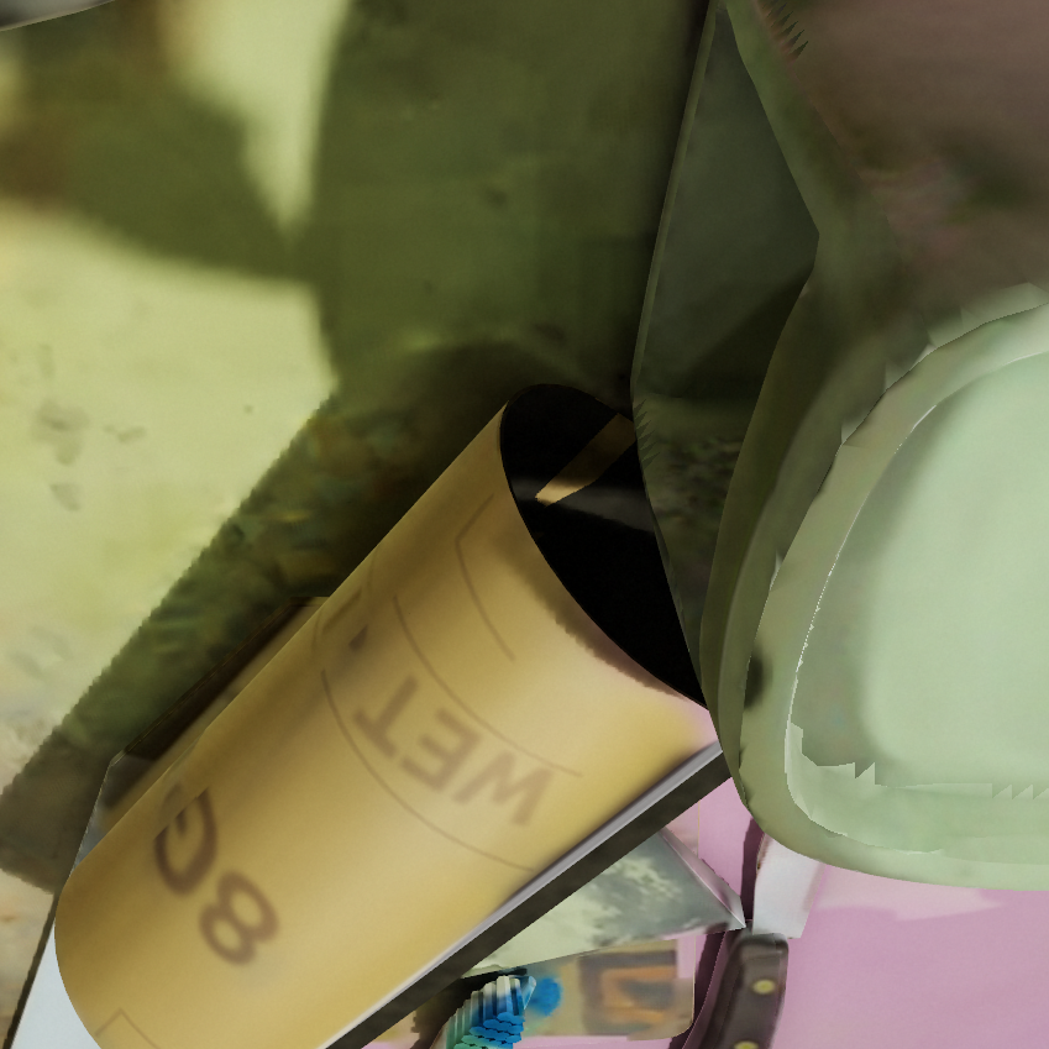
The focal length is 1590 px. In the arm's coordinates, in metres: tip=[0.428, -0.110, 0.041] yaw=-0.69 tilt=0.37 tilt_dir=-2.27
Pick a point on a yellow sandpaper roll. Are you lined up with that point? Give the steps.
Yellow sandpaper roll: at (467, 796)
Spot straight below the gripper: (435, 256)
Error right in the picture ~ 0.005 m
Error up in the picture ~ -0.053 m
Picture right, in the arm's axes = (cos(yaw), sin(yaw)) = (cos(-0.69), sin(-0.69)) = (0.771, -0.637)
Picture up, in the arm's axes = (-sin(yaw), cos(yaw)) = (0.637, 0.771)
Move = error right * picture right + error up * picture up = 0.005 * (0.771, -0.637) + (-0.053) * (0.637, 0.771) = (-0.030, -0.044) m
New position = tip + move = (0.428, -0.110) + (-0.030, -0.044) = (0.398, -0.154) m
Length of the move = sqrt((-0.030)**2 + (-0.044)**2) = 0.053 m
Lined up (within 0.02 m)? 0.053 >= 0.02, so no
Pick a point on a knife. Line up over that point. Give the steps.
Knife: at (746, 959)
Spot straight below the gripper: (435, 256)
Error right in the picture ~ 0.070 m
Error up in the picture ~ -0.164 m
Picture right, in the arm's axes = (cos(yaw), sin(yaw)) = (cos(-0.69), sin(-0.69)) = (0.771, -0.637)
Picture up, in the arm's axes = (-sin(yaw), cos(yaw)) = (0.637, 0.771)
Move = error right * picture right + error up * picture up = 0.070 * (0.771, -0.637) + (-0.164) * (0.637, 0.771) = (-0.050, -0.171) m
New position = tip + move = (0.428, -0.110) + (-0.050, -0.171) = (0.378, -0.281) m
Length of the move = sqrt((-0.050)**2 + (-0.171)**2) = 0.178 m
Lined up before the move (within 0.02 m)? 0.178 >= 0.02, so no
